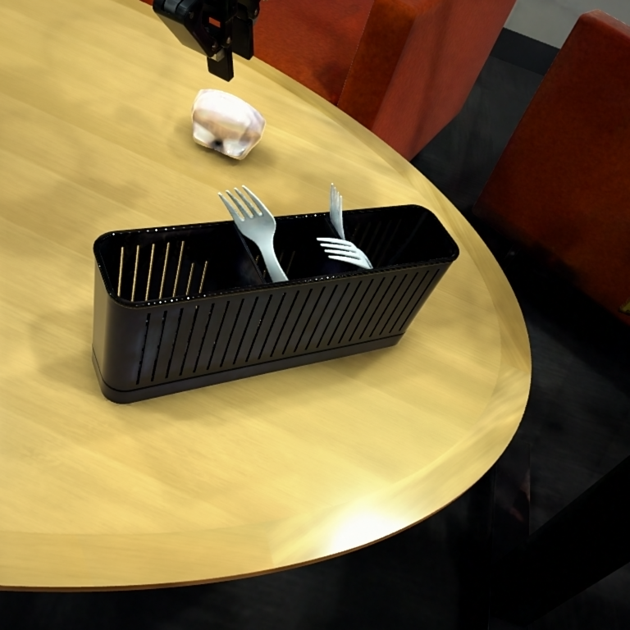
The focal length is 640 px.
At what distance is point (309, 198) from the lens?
0.66m

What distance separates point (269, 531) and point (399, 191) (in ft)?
1.42

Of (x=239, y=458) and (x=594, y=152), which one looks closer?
(x=239, y=458)

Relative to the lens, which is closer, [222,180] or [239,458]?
[239,458]

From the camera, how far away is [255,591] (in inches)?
36.38

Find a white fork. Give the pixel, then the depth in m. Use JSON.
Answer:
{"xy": [334, 211], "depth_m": 0.453}

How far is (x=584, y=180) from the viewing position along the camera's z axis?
4.065ft

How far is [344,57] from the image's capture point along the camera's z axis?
1.16 meters

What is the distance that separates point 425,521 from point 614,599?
349 mm

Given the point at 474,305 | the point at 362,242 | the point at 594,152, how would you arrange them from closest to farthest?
the point at 362,242 < the point at 474,305 < the point at 594,152

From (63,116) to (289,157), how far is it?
0.772 ft

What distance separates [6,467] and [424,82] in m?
1.02

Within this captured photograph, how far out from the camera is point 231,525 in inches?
16.05

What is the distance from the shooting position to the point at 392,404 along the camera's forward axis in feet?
1.68

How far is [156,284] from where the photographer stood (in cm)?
44.4

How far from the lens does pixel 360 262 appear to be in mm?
437

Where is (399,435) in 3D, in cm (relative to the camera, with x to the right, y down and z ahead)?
(6.5, 9.3, 49.2)

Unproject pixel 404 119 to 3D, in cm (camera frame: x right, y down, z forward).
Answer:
(16.8, -36.9, 120.2)
